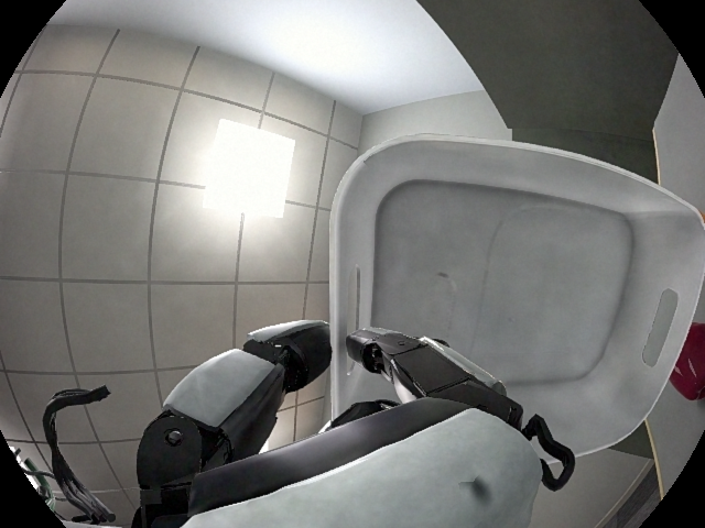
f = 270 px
### closer one? the spot at (466, 7) / the spot at (532, 218)
Between the spot at (532, 218) and the spot at (466, 7), the nearer to the camera turns out to be the spot at (532, 218).

### How far back from the lens is the spot at (180, 166) (millimeters)?
The distance between the lens and the spot at (180, 166) is 1301 mm.

### Depth estimate for the spot at (597, 252), please. Report lengths in millimeters.
In this image, the depth of the spot at (597, 252) is roughly 170 mm.

### How far is the spot at (162, 274) away from the spot at (597, 252) (millimeters)?
The spot at (162, 274) and the spot at (597, 252) are 1800 mm apart.

### What's the camera's distance to the spot at (198, 84) (millimeters)?
Judging by eye, the spot at (198, 84) is 1230 mm from the camera.

### Find the distance between the spot at (532, 218) and the spot at (340, 366). Report lengths in millimeters.
A straight line from the spot at (532, 218) to the spot at (340, 366) would be 180 mm long.

